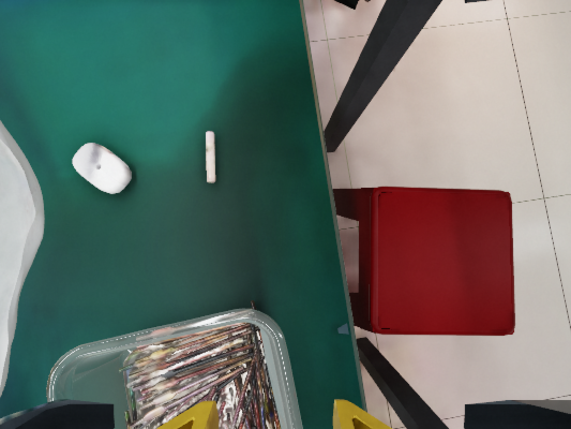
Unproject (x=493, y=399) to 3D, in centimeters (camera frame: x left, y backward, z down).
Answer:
(-63.6, -93.8, 56.5)

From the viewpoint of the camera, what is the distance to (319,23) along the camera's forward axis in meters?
1.005

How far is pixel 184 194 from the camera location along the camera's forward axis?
203 mm

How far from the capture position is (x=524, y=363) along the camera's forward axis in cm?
94.9

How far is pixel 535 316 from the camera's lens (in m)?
0.961

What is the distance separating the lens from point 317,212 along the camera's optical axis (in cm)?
20.5

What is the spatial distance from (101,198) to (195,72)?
0.104 m

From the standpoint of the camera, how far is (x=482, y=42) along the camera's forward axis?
102.1 centimetres

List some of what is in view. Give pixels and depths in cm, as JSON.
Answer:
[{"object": "thin white sleeve", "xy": [211, 162], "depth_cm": 19.9}, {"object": "white rounded block", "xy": [90, 160], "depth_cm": 19.1}]

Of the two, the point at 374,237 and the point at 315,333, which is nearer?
the point at 315,333

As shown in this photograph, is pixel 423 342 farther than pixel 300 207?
Yes

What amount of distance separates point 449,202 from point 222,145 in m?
0.413

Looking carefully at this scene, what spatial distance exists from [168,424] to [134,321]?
125mm

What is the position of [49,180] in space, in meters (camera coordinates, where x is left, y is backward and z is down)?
(0.151, -0.200, -0.022)

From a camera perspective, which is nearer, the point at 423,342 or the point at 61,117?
the point at 61,117

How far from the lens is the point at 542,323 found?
960 millimetres

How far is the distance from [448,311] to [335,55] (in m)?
0.852

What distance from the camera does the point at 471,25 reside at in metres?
1.024
